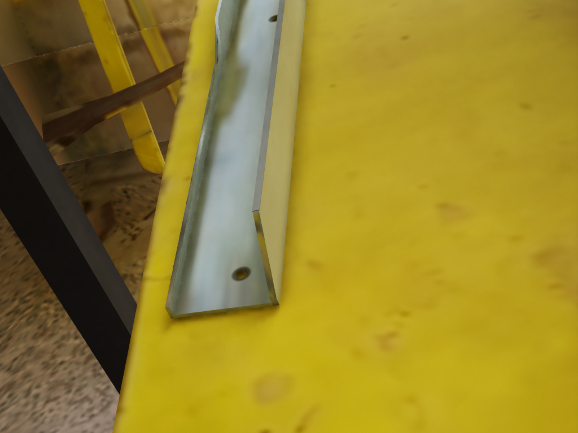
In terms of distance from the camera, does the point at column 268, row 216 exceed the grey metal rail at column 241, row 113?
no
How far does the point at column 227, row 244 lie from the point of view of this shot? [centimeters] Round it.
It's roughly 31cm from the lens.
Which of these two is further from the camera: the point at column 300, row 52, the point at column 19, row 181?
Looks like the point at column 19, row 181.
